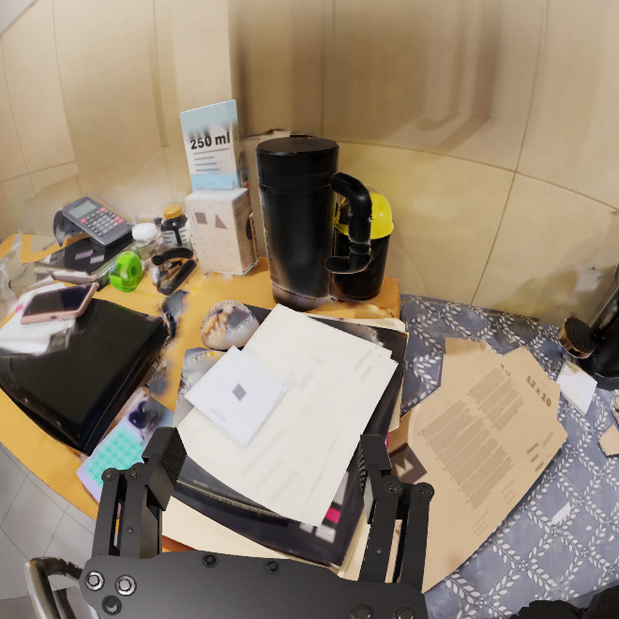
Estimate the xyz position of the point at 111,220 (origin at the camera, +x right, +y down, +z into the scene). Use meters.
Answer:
(-0.408, -0.183, 0.539)

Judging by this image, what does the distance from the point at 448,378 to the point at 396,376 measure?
0.14 metres

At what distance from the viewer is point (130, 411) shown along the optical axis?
0.33 meters

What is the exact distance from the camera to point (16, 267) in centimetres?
49.8

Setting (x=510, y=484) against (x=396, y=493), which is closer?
(x=396, y=493)

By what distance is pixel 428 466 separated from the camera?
0.34 meters

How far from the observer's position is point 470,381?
1.404ft

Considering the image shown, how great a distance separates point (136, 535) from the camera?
6.5cm

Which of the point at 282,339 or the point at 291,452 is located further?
the point at 282,339

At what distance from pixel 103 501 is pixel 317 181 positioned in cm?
33.8

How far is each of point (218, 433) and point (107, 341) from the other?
0.24 metres

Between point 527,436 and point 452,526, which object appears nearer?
point 452,526

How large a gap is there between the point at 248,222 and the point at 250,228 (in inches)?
0.57

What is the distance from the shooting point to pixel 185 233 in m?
0.56

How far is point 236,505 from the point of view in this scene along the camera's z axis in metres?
0.24

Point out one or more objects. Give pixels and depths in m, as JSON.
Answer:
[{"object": "white card", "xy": [240, 411], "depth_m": 0.290}, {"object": "white printed box", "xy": [224, 222], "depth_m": 0.467}, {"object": "white paper sheets", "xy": [337, 399], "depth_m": 0.308}, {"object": "black thermos", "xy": [314, 193], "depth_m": 0.340}]

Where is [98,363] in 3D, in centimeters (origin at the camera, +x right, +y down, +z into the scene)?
(-29.1, 7.3, 36.1)

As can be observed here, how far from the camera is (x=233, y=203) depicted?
439mm
